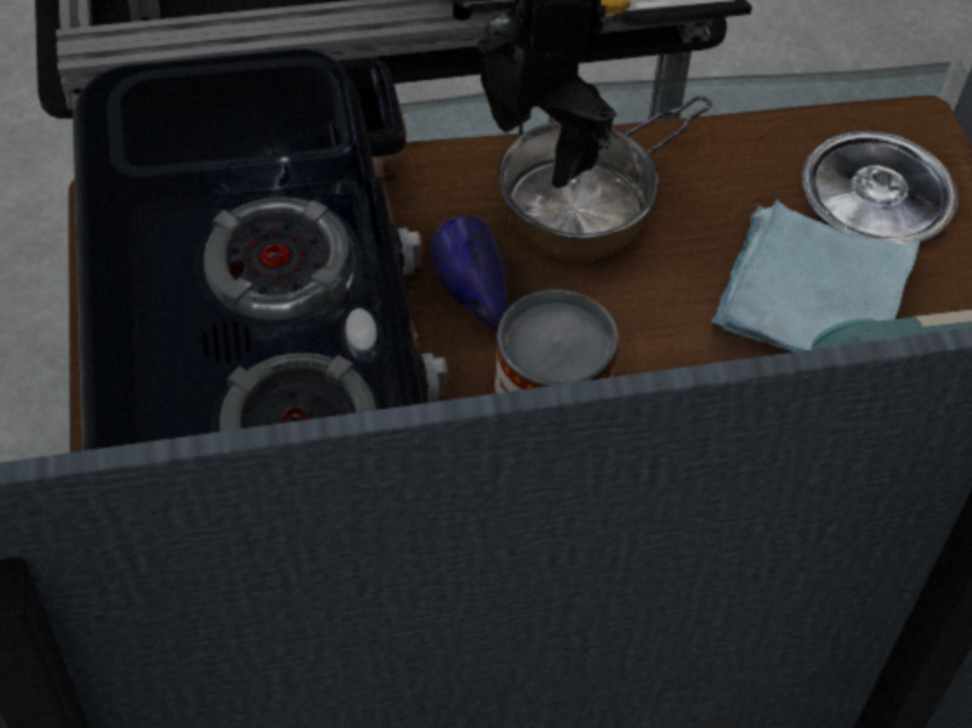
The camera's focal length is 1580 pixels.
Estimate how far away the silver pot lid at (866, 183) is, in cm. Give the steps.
Physical size ≈ 10.0 cm
Opposite edges: (802, 172), (957, 200)
Size in pixels = sqrt((957 - 802)^2 + (200 - 172)^2) = 158 px
Distance from the camera = focal length * physical size / size in pixels = 1580 * 10.0 / 158 = 100.0 cm
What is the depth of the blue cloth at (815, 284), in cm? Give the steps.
Physical size ≈ 10.4 cm
Opposite edges: (735, 261), (898, 309)
Size in pixels = sqrt((898 - 735)^2 + (309 - 261)^2) = 170 px
Distance from the camera = focal length * physical size / size in pixels = 1580 * 10.4 / 170 = 96.7 cm
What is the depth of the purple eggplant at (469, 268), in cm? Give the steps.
Physical size ≈ 7.1 cm
Opposite edges: (450, 219), (494, 329)
Size in pixels = sqrt((494 - 450)^2 + (329 - 219)^2) = 118 px
Distance from the camera = focal length * physical size / size in pixels = 1580 * 7.1 / 118 = 95.1 cm
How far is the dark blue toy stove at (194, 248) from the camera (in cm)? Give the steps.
Physical size ≈ 18.2 cm
Opposite edges: (76, 259), (398, 231)
Size in pixels = sqrt((398 - 76)^2 + (259 - 231)^2) = 323 px
Distance from the camera = focal length * physical size / size in pixels = 1580 * 18.2 / 323 = 89.0 cm
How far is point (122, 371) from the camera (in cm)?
84.2
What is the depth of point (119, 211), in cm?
91.5
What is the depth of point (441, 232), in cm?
93.0
